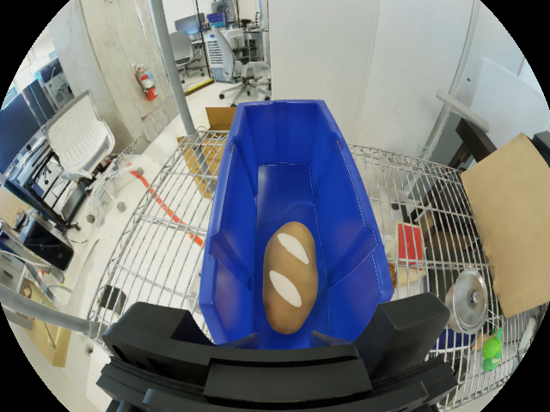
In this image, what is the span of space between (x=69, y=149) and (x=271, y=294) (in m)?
1.531

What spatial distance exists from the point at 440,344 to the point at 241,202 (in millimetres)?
832

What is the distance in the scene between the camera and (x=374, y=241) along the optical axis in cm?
14.3

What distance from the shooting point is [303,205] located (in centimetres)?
31.3

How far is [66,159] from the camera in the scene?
784 mm

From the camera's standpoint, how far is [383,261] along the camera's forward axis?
0.130 m

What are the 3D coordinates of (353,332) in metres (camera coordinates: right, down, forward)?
(0.071, 0.115, 0.147)

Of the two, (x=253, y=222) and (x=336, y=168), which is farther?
(x=253, y=222)

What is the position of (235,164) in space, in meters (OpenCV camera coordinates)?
(-0.043, -0.044, 0.208)

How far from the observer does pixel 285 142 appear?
0.338 metres

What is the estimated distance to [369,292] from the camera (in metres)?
0.133

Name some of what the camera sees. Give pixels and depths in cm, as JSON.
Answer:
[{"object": "brown bread loaf", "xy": [290, 307], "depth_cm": 19.2}, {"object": "chair", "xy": [86, 146], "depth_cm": 90.2}, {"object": "silver pot", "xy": [449, 294], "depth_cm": 20.1}, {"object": "silver lid", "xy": [471, 292], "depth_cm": 17.9}]

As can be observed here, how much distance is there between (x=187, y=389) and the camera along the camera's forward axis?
26mm

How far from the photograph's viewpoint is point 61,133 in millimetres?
664

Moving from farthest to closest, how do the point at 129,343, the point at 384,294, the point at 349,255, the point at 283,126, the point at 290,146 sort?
the point at 290,146
the point at 283,126
the point at 349,255
the point at 384,294
the point at 129,343

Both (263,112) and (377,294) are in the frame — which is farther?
(263,112)

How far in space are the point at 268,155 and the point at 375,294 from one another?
0.946 feet

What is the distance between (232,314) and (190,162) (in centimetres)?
101.5
